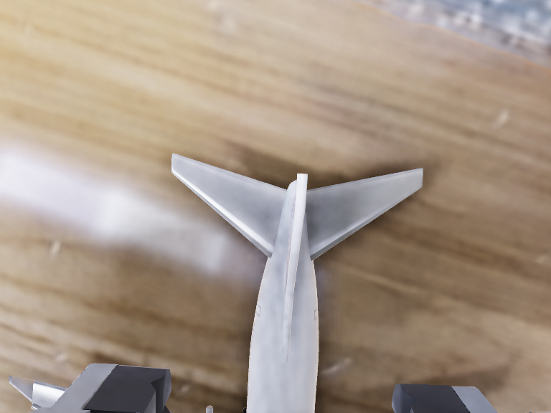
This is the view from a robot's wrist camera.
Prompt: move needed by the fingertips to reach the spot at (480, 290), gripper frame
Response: 5.4 cm to the right, then 1.2 cm up, then 3.5 cm forward

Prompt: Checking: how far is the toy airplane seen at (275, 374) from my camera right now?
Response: 10.0 cm

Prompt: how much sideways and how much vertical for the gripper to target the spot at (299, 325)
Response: 0.4 cm to the right, then 1.1 cm up

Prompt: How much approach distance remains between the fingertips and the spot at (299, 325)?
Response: 1.3 cm

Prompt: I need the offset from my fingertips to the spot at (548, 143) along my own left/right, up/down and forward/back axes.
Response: 6.9 cm to the right, then 5.2 cm up, then 3.5 cm forward

